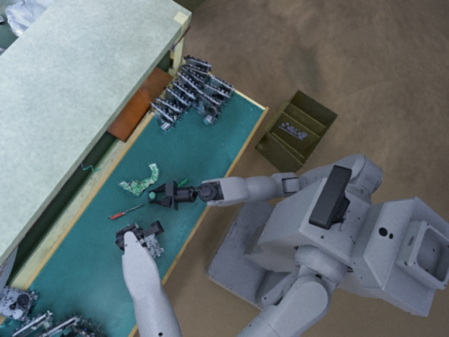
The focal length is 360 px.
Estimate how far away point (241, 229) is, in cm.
191.6
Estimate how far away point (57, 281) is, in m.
1.24
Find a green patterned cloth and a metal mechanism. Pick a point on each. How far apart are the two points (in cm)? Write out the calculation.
Green patterned cloth: at (137, 188), depth ≈ 135.7 cm
Metal mechanism: at (203, 107), depth ≈ 148.4 cm
Difference in the image plane ≈ 40.2 cm
Depth difference = 148.4 − 135.7 = 12.7 cm
Distance = √(difference in the image plane² + depth difference²) = √(40.2² + 12.7²) = 42.2 cm
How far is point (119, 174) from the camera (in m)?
1.38
